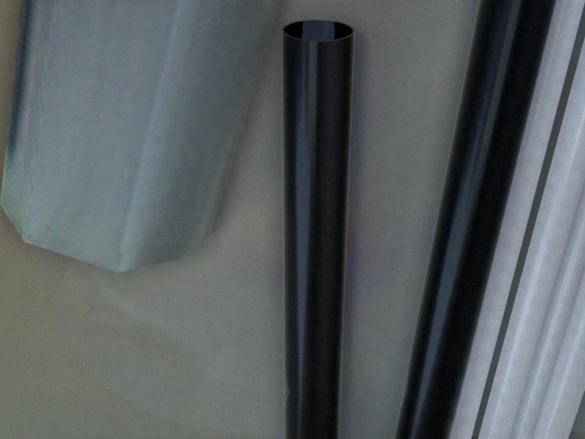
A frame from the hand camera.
What is the distance between the camera and the black straw located at column 322, row 192?
Options: 5.3 in | 10.5 in
5.3 in
At what distance from the camera does the point at column 153, row 186 appear?
Options: 18.9 in | 5.0 in | 2.5 in | 9.7 in
5.0 in
From the camera, how far is the point at column 57, row 211?
Options: 9.0 in | 5.0 in
5.0 in
Please tell me the depth of the point at column 245, row 46 as seen from the camera.
Options: 4.8 in | 10.6 in
4.8 in
How far would I have to move to get from the point at column 51, row 182 to the point at column 74, row 113 in a straight line (inches)?
0.5 in.
